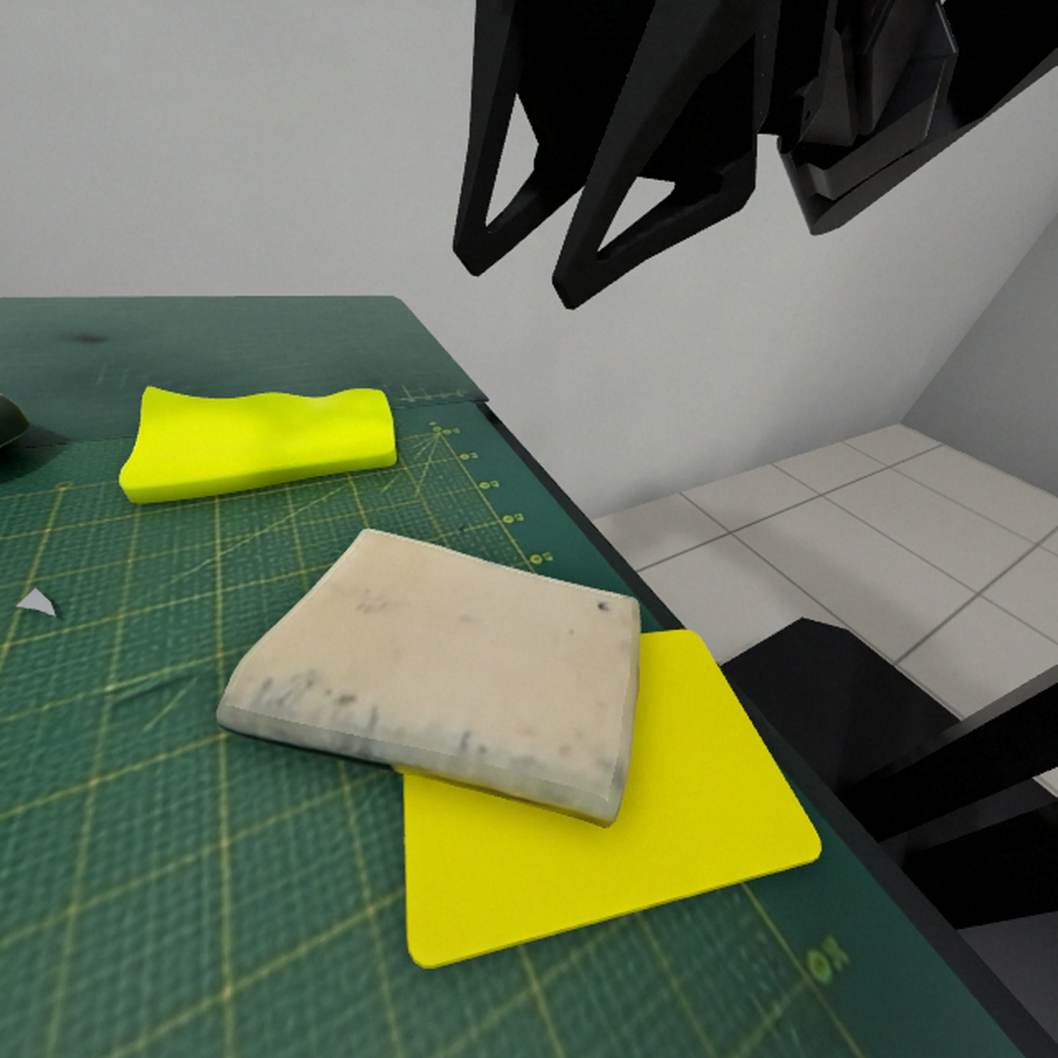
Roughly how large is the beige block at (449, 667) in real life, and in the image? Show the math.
True span ≈ 10.2 cm
Edge pixels: (274, 624), (634, 714)
Apparent span = √((634 - 274)² + (714 - 624)²) = 371 px
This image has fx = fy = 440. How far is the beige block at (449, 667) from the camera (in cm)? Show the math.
Distance = focal length · true span / apparent span = 440 · 10.2 / 371 = 12.1 cm
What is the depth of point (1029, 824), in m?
0.46
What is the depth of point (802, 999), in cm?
8.8
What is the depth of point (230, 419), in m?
0.21
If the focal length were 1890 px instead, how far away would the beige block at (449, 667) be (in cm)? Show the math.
Distance = focal length · true span / apparent span = 1890 · 10.2 / 371 = 52.0 cm
